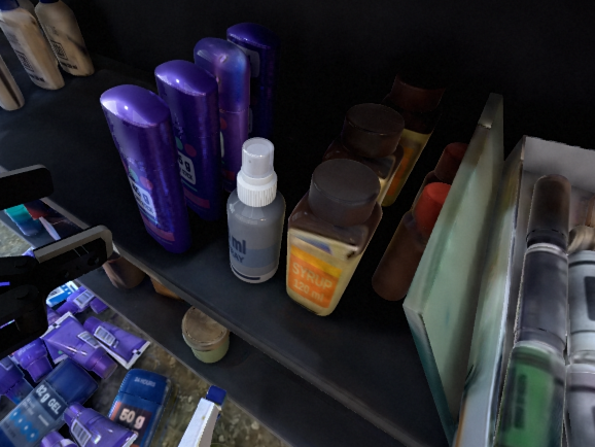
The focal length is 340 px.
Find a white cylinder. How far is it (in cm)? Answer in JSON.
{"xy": [593, 298], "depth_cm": 14.7}
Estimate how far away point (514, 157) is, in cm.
21.8
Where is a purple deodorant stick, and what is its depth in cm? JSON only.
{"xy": [166, 229], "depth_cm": 25.4}
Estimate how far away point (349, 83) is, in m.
0.337
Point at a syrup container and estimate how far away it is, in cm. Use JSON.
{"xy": [321, 266], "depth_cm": 19.1}
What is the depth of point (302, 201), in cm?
18.4
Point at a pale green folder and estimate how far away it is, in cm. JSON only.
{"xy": [433, 329], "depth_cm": 12.5}
